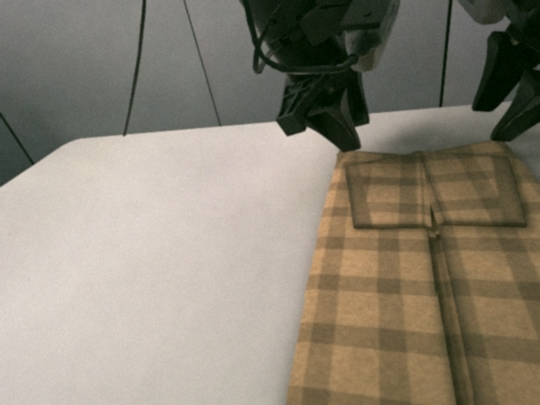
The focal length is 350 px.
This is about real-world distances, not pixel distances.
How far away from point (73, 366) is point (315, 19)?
308mm

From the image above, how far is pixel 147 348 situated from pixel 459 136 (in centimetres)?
37.4

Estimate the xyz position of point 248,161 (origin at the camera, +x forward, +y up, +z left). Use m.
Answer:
(0.432, 0.051, 0.027)

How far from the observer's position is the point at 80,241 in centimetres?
35.8

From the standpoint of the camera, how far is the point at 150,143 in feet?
1.787

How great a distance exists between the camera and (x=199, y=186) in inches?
15.90

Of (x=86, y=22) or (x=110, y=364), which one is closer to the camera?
(x=110, y=364)

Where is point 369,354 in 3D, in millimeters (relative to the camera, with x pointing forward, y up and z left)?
(193, -85, -56)

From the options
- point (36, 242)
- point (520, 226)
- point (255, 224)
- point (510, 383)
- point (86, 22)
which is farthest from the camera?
point (86, 22)

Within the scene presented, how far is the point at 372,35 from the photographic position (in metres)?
0.222

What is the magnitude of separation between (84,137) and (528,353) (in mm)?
751

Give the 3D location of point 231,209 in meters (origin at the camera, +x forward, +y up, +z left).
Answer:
(0.353, -0.007, 0.039)

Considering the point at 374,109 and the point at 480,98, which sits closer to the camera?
the point at 480,98

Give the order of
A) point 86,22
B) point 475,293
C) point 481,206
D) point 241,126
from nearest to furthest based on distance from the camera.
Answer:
point 475,293 < point 481,206 < point 241,126 < point 86,22

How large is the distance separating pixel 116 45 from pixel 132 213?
14.83 inches

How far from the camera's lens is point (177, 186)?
1.363ft

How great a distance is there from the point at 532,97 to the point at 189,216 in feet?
1.036

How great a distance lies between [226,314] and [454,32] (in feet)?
1.799

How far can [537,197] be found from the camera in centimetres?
27.0

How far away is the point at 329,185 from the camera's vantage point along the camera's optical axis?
35.6 centimetres

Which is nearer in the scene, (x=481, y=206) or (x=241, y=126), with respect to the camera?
(x=481, y=206)

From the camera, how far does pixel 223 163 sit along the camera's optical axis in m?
0.442

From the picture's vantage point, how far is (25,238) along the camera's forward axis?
1.258 ft
